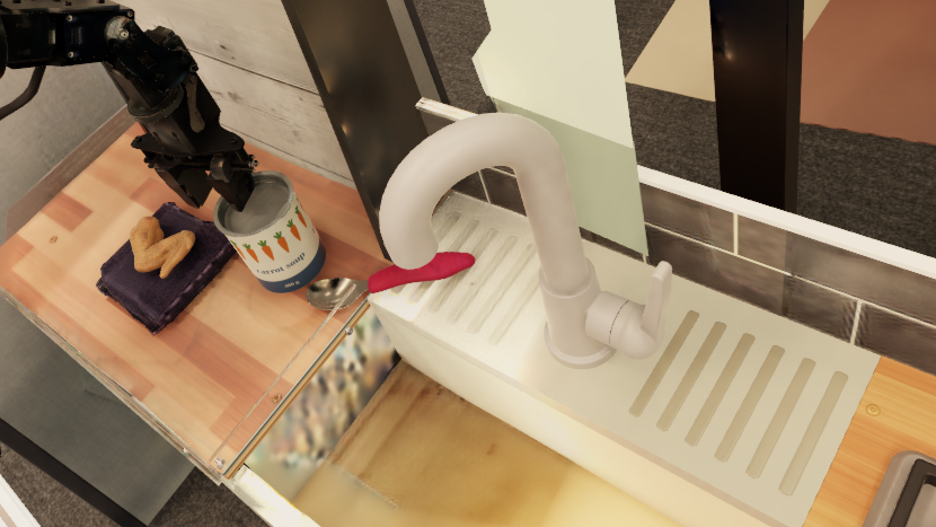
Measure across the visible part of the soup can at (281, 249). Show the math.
Actual span ≈ 6.1 cm
Endpoints: (250, 270), (315, 228)
Span in pixels = sqrt((315 - 250)^2 + (270 - 228)^2) = 77 px
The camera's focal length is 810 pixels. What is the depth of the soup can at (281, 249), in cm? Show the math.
Distance from the camera = focal length * actual span / span in pixels = 810 * 6.1 / 77 = 64.2 cm
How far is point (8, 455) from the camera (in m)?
1.301
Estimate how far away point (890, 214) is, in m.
1.114
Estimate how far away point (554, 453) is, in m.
0.599
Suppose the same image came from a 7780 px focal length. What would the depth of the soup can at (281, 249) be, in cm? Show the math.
Distance from the camera = focal length * actual span / span in pixels = 7780 * 6.1 / 77 = 616.3 cm
